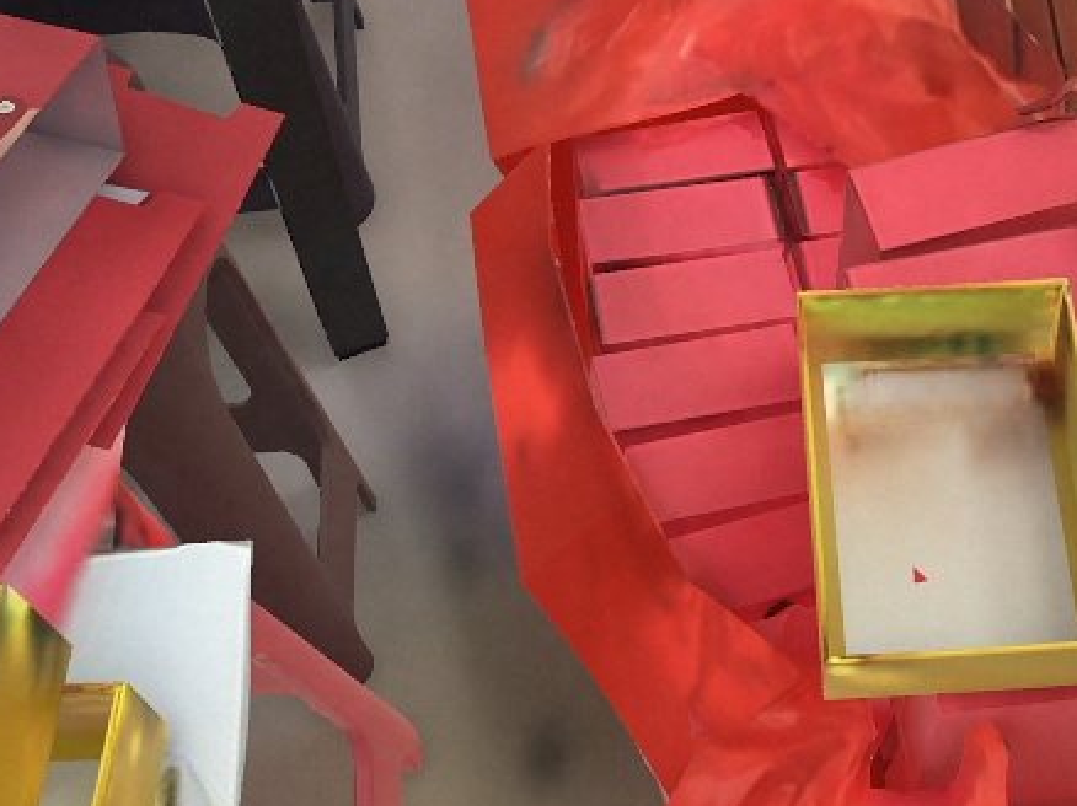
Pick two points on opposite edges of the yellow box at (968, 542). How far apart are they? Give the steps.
True span: about 18.0 cm
Edge pixels: (949, 285), (979, 690)
Span in pixels = sqrt((979 - 949)^2 + (690 - 285)^2) = 406 px
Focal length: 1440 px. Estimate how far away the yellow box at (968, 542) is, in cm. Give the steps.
Distance = focal length * true span / span in pixels = 1440 * 18.0 / 406 = 63.8 cm
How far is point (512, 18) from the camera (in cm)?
107.9
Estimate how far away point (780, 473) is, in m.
0.844
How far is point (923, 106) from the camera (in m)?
0.903
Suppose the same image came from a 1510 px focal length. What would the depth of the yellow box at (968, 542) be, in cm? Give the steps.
Distance = focal length * true span / span in pixels = 1510 * 18.0 / 406 = 66.9 cm
